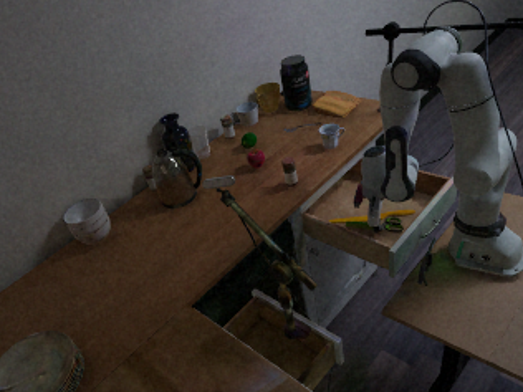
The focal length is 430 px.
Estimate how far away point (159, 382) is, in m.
1.166
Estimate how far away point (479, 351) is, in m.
1.144
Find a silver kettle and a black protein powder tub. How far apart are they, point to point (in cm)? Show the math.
Silver kettle: pixel (177, 179), depth ≈ 167.2 cm
Black protein powder tub: pixel (293, 80), depth ≈ 200.1 cm
Offset in the image plane ≈ 71.3 cm
Depth offset = 200.1 - 167.2 = 32.9 cm
Straight-line distance = √(offset in the image plane² + depth offset²) = √(71.3² + 32.9²) = 78.5 cm
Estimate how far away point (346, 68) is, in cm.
266.8
